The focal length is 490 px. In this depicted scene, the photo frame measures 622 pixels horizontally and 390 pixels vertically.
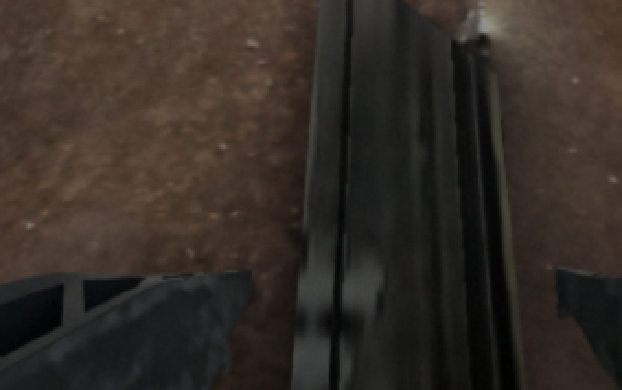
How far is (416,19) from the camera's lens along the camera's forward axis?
0.118m

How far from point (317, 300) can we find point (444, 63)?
0.061 meters

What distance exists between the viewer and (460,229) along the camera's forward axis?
101 millimetres

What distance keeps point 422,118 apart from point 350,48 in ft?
0.088

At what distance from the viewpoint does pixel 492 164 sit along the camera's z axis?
0.104 m

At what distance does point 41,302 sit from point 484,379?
7.5cm

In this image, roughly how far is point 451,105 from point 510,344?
5.2cm

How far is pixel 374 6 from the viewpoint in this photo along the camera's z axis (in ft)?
0.396

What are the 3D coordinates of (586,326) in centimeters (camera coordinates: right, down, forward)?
(4.9, 2.3, 8.2)

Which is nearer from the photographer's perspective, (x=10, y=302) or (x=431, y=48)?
(x=10, y=302)

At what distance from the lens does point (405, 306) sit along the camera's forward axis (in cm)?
9.9

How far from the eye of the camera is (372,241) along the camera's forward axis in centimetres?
10.4

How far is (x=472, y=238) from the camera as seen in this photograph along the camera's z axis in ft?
0.338

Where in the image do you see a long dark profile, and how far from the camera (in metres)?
[433,287], 0.099 metres

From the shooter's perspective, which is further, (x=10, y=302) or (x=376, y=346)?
(x=376, y=346)

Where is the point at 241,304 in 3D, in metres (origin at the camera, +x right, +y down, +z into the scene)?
(-0.012, 0.020, 0.101)

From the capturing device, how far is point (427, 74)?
0.113 m
